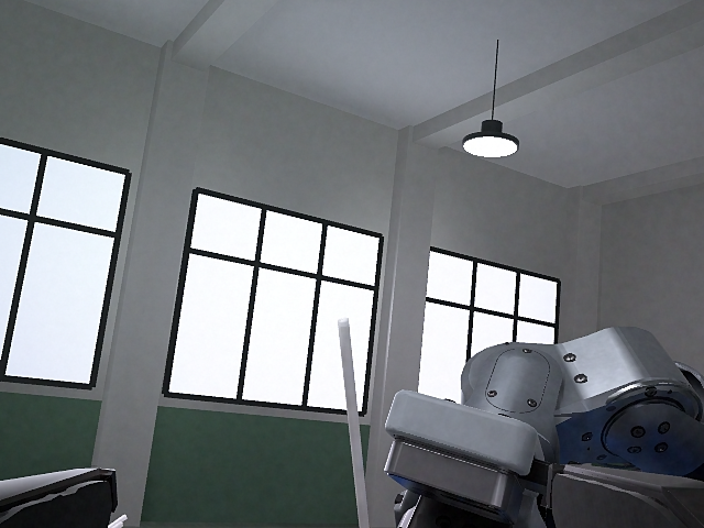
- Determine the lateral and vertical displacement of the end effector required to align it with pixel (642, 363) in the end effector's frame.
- 13.3 centimetres to the right, then 6.4 centimetres down
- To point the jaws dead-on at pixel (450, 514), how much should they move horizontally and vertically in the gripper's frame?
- 3.8 centimetres to the right, then 10.0 centimetres down
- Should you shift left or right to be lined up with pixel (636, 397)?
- Right
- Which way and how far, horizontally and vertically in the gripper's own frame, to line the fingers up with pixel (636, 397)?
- 12.7 centimetres to the right, then 7.7 centimetres down
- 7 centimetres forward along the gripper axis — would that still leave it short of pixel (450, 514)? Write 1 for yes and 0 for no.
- 1
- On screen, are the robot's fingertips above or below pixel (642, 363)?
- Below
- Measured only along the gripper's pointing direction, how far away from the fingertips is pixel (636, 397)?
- 21.5 centimetres
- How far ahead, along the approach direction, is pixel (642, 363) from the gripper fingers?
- 22.4 centimetres
